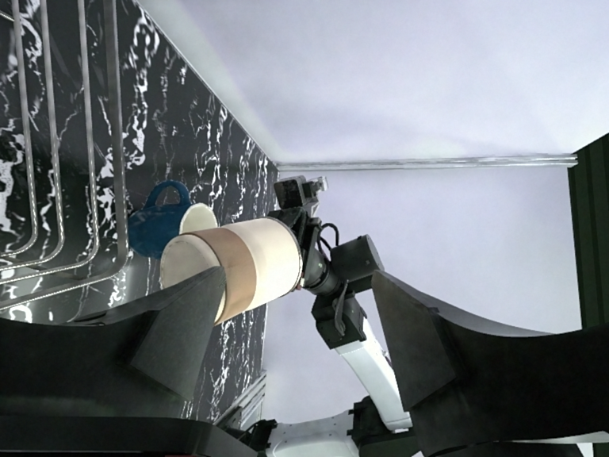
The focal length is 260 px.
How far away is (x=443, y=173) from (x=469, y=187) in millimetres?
92

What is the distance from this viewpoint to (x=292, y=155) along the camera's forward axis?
94.9 centimetres

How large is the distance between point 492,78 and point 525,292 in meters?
0.626

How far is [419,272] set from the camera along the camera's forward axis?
0.860 m

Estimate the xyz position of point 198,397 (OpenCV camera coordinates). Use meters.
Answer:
(-0.216, 0.344, 0.536)

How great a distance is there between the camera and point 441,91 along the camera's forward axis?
569 mm

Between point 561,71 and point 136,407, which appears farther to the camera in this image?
point 561,71

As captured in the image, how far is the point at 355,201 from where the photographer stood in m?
0.947

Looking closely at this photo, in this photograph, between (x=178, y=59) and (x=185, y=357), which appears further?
(x=178, y=59)

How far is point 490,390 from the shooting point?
63mm

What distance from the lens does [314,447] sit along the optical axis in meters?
0.497

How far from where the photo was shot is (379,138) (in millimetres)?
785

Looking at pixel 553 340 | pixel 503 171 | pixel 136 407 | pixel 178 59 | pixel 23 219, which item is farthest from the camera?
pixel 503 171

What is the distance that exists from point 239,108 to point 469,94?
0.539 meters

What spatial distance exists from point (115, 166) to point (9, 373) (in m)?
0.225

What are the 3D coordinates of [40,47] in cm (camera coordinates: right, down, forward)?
(-26.2, -18.0, 26.0)

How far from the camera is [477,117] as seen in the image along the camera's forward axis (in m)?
0.650
